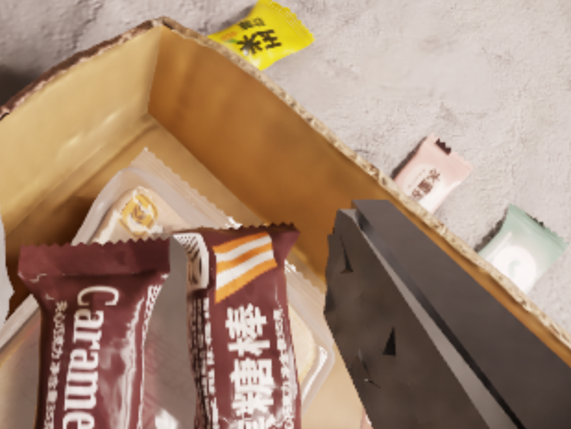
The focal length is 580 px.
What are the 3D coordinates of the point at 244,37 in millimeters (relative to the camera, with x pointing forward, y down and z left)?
(244, -74, 18)

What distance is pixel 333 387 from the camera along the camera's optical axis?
223 mm

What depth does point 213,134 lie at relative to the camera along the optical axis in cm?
20.9

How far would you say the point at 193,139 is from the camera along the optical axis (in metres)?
0.220

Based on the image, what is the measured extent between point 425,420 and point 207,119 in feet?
0.553

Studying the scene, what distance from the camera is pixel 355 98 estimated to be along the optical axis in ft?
0.867

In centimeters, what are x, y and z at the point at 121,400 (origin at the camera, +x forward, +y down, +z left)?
(15.4, 5.0, 4.4)

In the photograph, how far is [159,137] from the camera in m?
0.225

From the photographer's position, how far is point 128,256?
0.557ft

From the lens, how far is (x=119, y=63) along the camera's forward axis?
17.5cm

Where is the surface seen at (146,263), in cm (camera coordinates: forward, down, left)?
(17.0, 1.5, 4.2)

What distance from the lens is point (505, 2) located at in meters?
0.303

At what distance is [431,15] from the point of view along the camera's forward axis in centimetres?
28.8

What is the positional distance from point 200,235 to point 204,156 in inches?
2.13

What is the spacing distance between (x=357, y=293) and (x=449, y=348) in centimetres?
1.5
